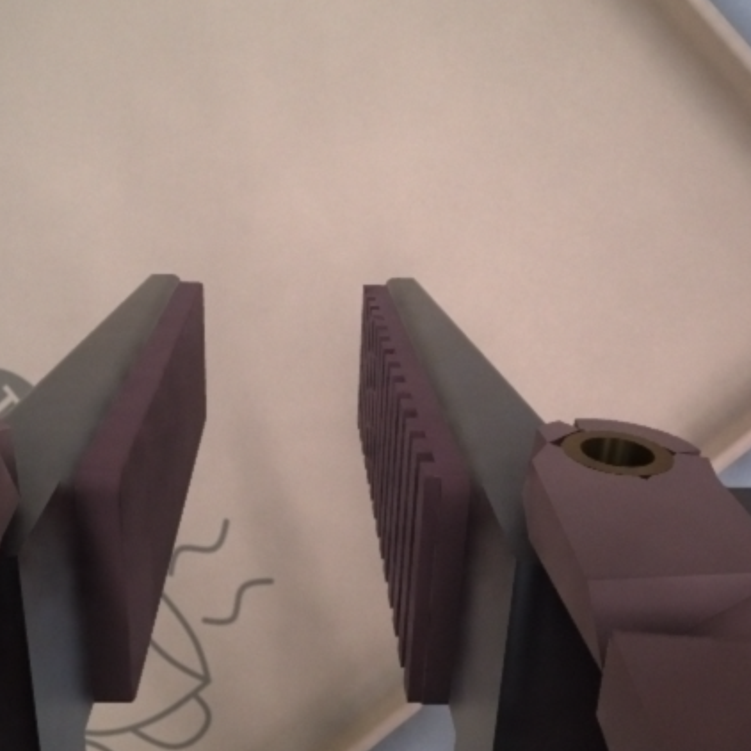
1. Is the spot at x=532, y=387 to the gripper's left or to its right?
Right!
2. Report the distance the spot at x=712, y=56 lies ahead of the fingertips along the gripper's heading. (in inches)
It's 3.6 inches.
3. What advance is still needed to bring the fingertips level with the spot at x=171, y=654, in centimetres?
About 6.6 centimetres along the axis.
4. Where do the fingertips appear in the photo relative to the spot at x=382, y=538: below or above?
The fingertips appear above the spot at x=382, y=538 in the photo.
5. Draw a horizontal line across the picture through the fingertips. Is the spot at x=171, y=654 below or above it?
In the picture, the spot at x=171, y=654 is below the fingertips.
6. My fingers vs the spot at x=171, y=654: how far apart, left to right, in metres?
About 0.029 metres to the left, I think.
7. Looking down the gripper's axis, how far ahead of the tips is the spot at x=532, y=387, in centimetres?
The spot at x=532, y=387: 7.8 centimetres.
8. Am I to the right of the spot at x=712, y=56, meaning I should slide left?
No
